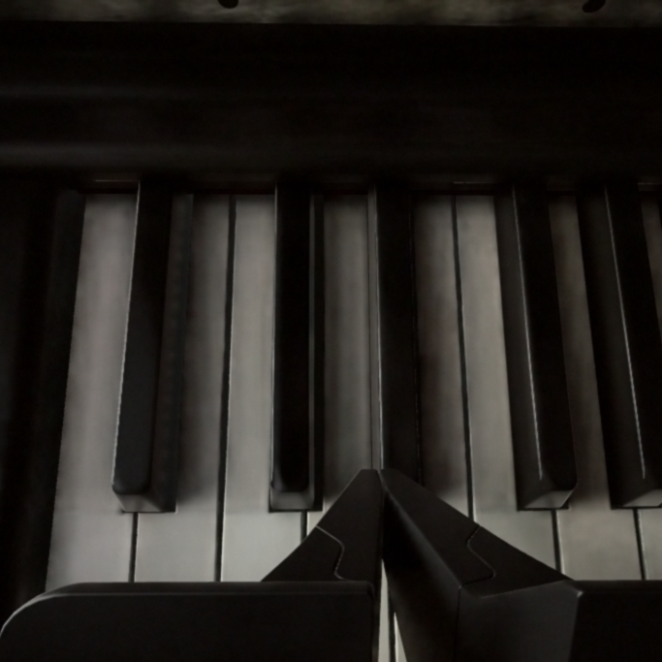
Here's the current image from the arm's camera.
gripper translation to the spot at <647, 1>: 0.055 metres right, 0.104 metres up, 0.015 metres forward.
